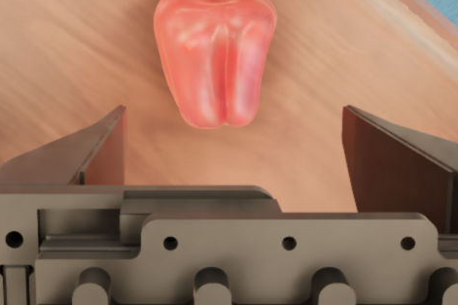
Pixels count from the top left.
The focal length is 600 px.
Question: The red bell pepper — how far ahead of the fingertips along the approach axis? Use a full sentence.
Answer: The gripper's remaining advance to be level with the red bell pepper is 47 mm.

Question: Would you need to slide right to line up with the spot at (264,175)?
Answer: Yes.

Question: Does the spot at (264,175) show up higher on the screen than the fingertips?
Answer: No.

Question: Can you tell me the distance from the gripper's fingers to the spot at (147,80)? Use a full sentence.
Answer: Distance from the claw tips to the spot at (147,80) is estimated at 98 mm.

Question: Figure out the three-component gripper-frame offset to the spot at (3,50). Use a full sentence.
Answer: Using the gripper's own axes, the move from the fingertips to the spot at (3,50) is 101 mm left, 14 mm up and 92 mm forward.

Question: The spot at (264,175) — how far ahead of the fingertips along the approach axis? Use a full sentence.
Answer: The spot at (264,175) lies ahead of the gripper tips, along the gripper axis, by 98 mm.

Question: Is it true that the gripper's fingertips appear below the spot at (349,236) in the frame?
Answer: No.

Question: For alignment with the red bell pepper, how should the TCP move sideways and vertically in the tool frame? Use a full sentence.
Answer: To point right at the red bell pepper, I need to shift 1 mm left and 7 mm up.

